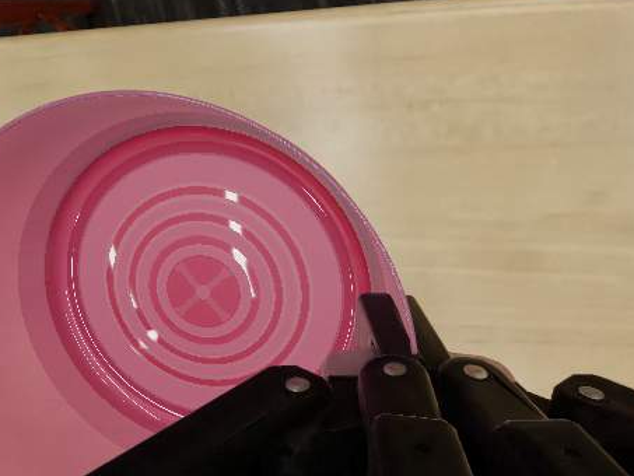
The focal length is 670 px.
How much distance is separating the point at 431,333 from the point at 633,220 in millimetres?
144

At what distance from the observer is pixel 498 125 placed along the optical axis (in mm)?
250

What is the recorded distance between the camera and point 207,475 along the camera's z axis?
9.2 centimetres

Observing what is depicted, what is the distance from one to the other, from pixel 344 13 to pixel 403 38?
0.93 inches

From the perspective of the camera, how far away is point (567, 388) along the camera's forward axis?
0.12m

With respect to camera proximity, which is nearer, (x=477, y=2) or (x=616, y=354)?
(x=477, y=2)

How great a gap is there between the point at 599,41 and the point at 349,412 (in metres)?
0.18

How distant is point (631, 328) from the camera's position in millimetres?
265

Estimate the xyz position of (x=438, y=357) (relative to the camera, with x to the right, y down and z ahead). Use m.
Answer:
(0.023, 0.023, 0.134)

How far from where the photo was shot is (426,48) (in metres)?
0.25

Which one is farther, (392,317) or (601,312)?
(601,312)

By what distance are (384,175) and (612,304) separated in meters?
0.10

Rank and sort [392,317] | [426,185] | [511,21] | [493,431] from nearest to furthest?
[493,431]
[392,317]
[511,21]
[426,185]

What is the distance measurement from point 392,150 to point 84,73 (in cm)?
13.0

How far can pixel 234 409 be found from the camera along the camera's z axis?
0.11m

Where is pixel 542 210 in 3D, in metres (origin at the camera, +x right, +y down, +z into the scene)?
(0.083, -0.010, 0.257)

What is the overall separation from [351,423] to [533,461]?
3.2 centimetres

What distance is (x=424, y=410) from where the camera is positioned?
0.11 metres

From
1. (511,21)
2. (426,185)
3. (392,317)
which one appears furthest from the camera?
(426,185)

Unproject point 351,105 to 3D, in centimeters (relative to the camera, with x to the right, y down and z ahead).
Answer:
(1.3, -5.1, 25.5)

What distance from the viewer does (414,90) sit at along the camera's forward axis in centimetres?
25.1

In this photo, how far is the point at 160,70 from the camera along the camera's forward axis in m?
0.26

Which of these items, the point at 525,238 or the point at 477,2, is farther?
the point at 525,238
